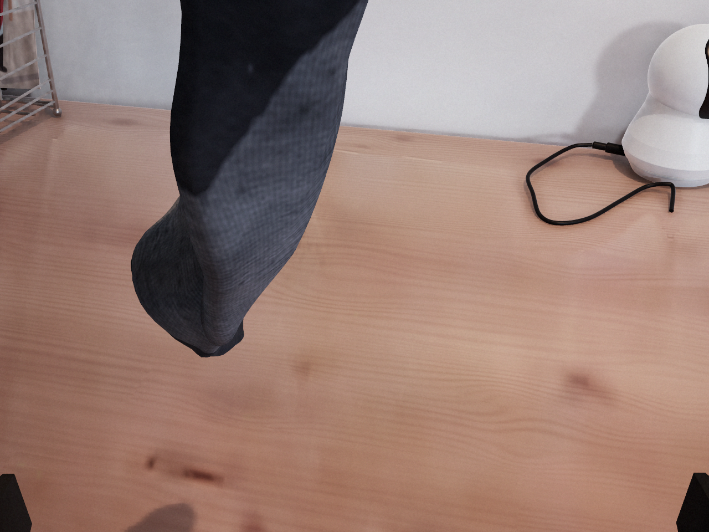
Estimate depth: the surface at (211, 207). 15 cm.
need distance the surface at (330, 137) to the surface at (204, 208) 3 cm.
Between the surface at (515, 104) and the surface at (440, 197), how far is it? 15 cm.
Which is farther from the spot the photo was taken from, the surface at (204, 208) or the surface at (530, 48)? The surface at (530, 48).
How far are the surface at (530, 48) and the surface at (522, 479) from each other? 43 cm.
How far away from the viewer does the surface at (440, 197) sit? 62 cm.
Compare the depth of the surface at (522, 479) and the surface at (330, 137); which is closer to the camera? The surface at (330, 137).
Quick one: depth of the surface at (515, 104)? 72 cm.
